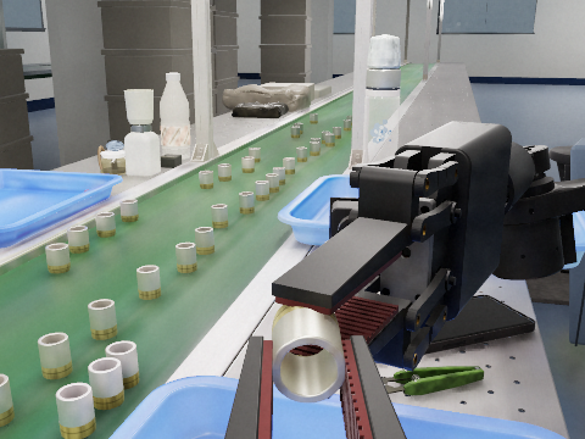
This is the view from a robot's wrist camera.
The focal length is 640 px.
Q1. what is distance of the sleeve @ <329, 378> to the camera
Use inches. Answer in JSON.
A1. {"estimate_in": 7.9}

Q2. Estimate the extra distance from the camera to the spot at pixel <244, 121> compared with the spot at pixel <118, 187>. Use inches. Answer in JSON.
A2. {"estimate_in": 35.3}

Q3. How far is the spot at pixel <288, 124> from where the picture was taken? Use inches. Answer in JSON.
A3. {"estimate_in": 79.1}

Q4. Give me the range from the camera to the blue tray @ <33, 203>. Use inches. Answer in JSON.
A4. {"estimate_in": 39.5}

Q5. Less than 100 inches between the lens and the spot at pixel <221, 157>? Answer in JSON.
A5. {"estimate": true}

